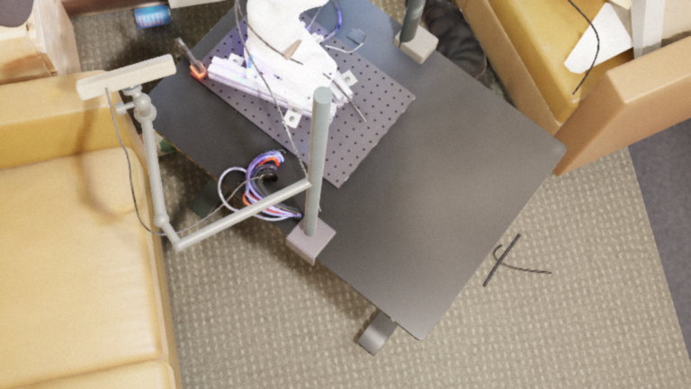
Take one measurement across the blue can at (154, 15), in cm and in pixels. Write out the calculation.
True span ≈ 12.0 cm
Endpoints: (134, 19), (169, 13)
Span in the image = √((169 − 134)² + (19 − 13)²) = 36 px
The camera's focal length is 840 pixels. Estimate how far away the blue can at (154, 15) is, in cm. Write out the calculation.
Distance = focal length × true span ÷ span in the image = 840 × 12.0 ÷ 36 = 280.0 cm
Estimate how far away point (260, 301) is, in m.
2.614
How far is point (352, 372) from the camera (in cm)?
256.6
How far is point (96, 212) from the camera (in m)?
2.185
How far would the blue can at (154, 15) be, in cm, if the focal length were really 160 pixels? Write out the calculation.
Distance = focal length × true span ÷ span in the image = 160 × 12.0 ÷ 36 = 53.3 cm
